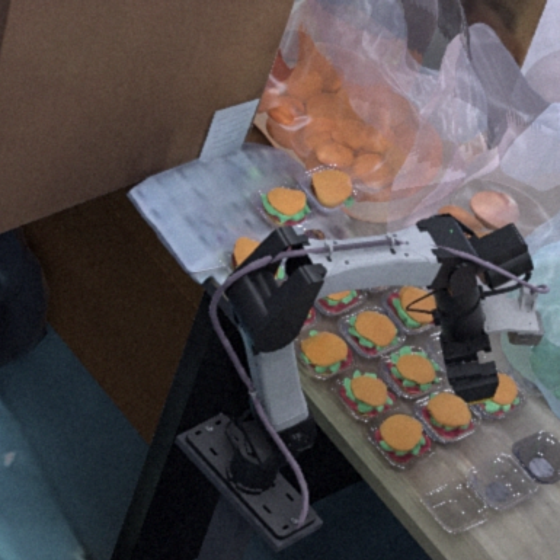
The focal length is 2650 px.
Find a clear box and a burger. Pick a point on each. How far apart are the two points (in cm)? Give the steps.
Clear box: at (511, 489), depth ≈ 357.2 cm
Burger: at (396, 435), depth ≈ 353.9 cm
Difference across the image ≈ 17.2 cm
Depth difference = 357.2 - 353.9 = 3.3 cm
Distance = √(difference across the image² + depth difference²) = √(17.2² + 3.3²) = 17.5 cm
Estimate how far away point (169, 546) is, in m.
4.188
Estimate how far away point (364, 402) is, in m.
3.566
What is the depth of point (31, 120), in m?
3.452
